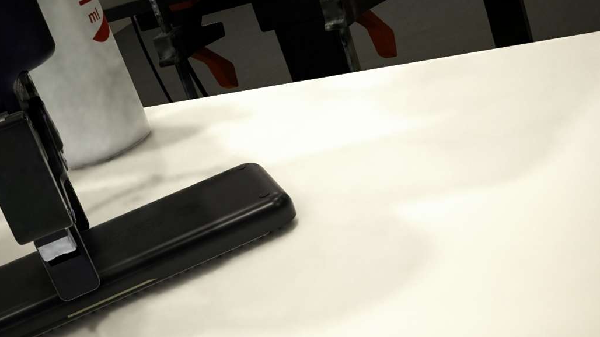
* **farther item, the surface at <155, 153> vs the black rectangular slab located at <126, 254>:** The surface at <155, 153>
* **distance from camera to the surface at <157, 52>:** 36.3 inches
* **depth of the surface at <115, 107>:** 27.9 inches
